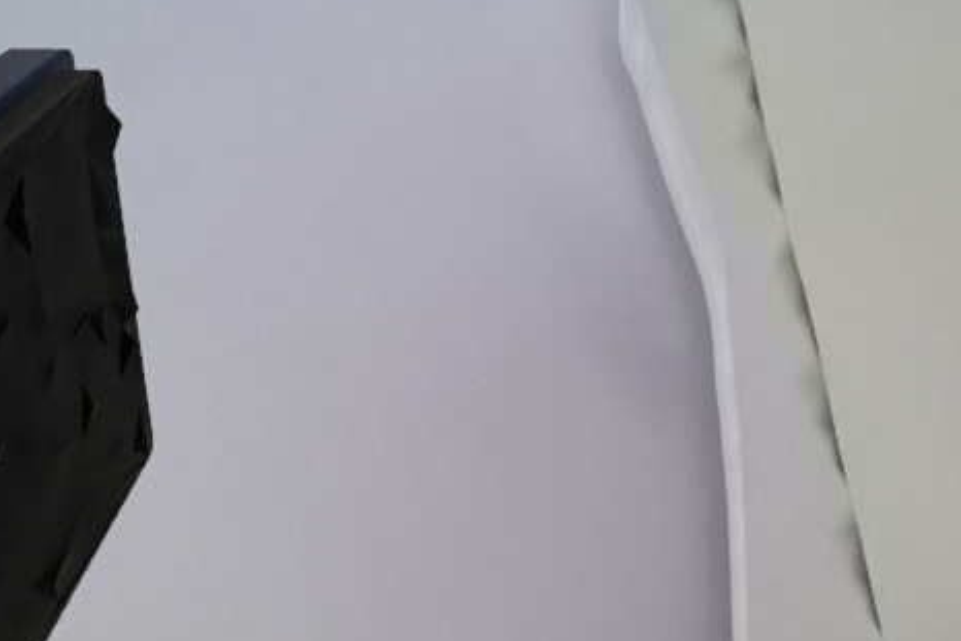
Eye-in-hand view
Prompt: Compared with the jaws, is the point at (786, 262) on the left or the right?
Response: Right

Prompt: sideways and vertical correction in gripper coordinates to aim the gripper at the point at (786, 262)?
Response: 3.6cm to the right, then 7.6cm down

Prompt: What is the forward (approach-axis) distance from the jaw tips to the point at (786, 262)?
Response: 18.9cm

